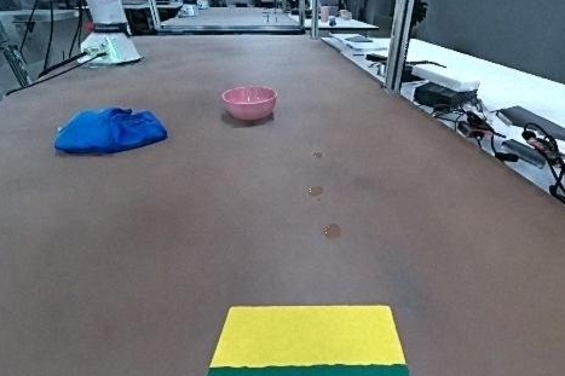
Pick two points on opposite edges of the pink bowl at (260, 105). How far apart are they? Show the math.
True size ≈ 12.3 cm
Opposite edges: (223, 103), (275, 103)
Apparent size = 275 - 223 = 52 px
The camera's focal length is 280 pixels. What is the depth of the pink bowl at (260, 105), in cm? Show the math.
Distance from the camera = focal length × true size / apparent size = 280 × 12.3 / 52 = 66.2 cm
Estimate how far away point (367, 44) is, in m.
1.75
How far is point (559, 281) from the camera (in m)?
0.33
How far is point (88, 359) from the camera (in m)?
0.25
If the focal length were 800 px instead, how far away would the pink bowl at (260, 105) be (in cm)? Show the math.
Distance from the camera = focal length × true size / apparent size = 800 × 12.3 / 52 = 189.2 cm
